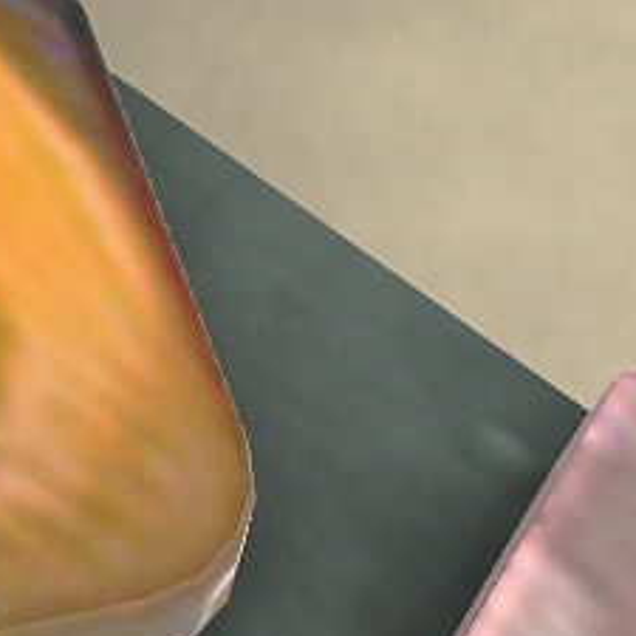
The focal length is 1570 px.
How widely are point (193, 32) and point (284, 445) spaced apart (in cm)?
110.9

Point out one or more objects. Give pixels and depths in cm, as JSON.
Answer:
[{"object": "yellow-orange handle", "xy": [4, 422], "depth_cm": 15.9}]

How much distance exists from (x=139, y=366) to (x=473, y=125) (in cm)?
110.0

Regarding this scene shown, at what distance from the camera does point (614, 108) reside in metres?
1.26

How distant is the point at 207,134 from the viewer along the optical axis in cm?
123.1

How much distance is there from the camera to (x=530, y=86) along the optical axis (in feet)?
4.15

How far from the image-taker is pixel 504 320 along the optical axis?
1.17 meters

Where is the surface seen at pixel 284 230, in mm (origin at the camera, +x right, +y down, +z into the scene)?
(-5, -12, 210)

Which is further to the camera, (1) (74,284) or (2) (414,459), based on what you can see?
(2) (414,459)

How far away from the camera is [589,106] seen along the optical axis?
4.127 ft

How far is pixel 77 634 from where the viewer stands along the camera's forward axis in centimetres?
15.7

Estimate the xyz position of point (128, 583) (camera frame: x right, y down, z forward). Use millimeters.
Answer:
(-19, 26, 154)

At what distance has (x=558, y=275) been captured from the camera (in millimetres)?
1190

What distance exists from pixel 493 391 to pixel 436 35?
1.11 metres

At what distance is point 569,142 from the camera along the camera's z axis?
124.2 centimetres

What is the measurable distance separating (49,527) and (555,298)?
104.7cm
